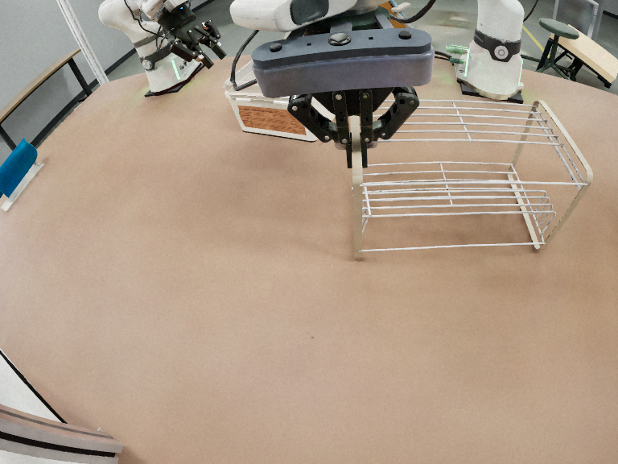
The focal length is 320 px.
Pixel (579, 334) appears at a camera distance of 32.2 centimetres.
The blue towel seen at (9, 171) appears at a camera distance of 77.2 centimetres.
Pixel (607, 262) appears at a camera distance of 36.8 centimetres.
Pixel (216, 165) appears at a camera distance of 65.4 centimetres.
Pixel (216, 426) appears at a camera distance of 34.9 centimetres.
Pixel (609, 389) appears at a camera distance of 26.2 centimetres.
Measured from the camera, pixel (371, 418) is 33.0 centimetres away.
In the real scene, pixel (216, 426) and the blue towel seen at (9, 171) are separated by 115.3 centimetres, point to point.
